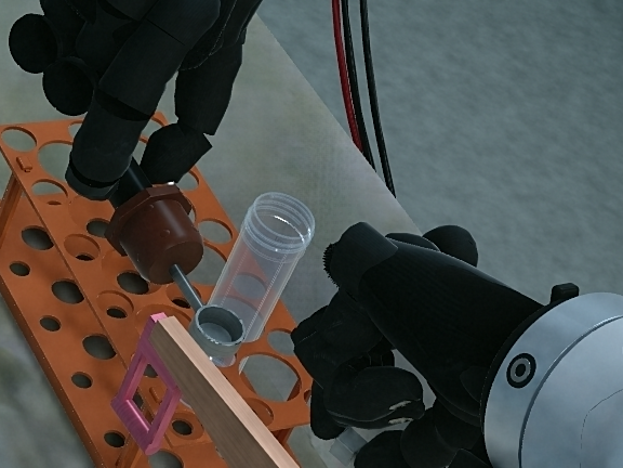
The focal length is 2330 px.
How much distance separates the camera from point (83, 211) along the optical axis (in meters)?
1.172

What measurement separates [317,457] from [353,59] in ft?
1.241

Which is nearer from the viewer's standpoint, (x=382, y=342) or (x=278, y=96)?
(x=382, y=342)

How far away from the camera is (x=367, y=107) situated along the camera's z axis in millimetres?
2621

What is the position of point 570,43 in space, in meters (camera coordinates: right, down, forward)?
(0.319, -0.233, 2.869)

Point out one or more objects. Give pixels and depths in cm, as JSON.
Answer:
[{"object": "spoon", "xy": [170, 258], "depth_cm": 94.4}, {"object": "clear test tube", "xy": [264, 278], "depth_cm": 104.1}]

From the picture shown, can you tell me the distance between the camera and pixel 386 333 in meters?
0.865

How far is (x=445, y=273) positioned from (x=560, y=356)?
0.079m

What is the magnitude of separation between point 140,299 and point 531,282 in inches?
57.97

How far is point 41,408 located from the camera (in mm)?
1075

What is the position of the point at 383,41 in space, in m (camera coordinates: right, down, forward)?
(0.084, -0.224, 2.727)

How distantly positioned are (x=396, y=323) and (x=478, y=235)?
1.677 meters

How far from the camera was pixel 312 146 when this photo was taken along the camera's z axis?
4.233ft

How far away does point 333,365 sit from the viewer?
0.877m

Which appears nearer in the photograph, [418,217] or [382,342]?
[382,342]

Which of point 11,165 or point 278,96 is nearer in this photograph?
point 11,165

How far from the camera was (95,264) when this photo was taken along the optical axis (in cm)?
106.9

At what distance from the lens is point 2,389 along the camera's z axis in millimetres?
1075
